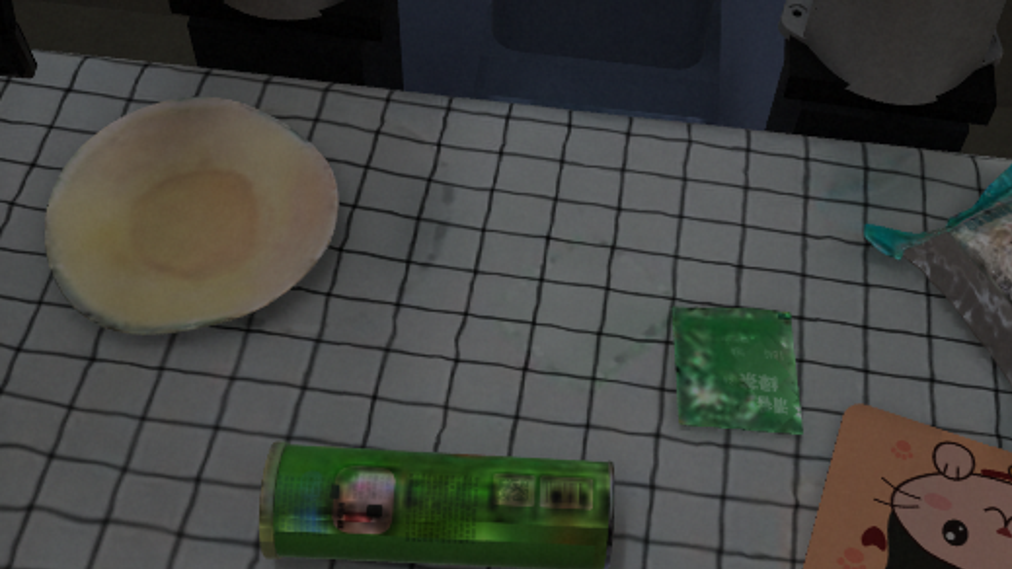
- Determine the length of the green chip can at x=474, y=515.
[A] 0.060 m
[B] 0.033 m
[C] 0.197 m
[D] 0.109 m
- C
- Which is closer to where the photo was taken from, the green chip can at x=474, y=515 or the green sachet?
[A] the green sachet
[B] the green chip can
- B
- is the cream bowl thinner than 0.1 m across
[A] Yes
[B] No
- B
